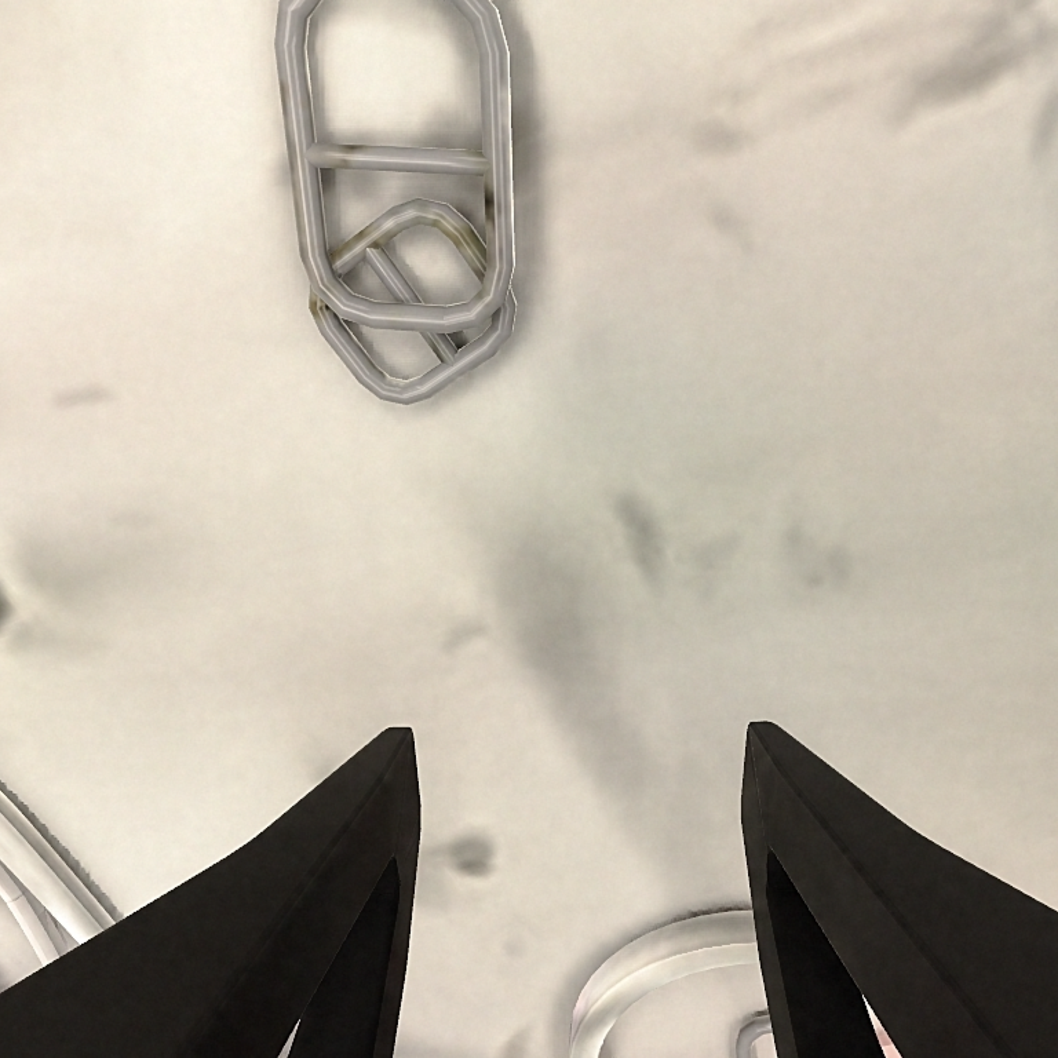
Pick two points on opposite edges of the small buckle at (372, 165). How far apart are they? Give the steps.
Actual size ≈ 2.4 cm
Edges: (289, 168), (512, 162)
Size in pixels = √((512 - 289)² + (168 - 162)²) = 223 px
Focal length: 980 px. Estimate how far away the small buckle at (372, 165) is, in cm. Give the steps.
Distance = focal length × actual size / size in pixels = 980 × 2.4 / 223 = 10.5 cm
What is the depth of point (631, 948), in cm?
17.1
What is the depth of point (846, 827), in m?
0.080
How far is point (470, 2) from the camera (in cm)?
9.5
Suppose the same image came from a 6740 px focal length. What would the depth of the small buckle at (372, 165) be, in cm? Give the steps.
Distance = focal length × actual size / size in pixels = 6740 × 2.4 / 223 = 72.5 cm
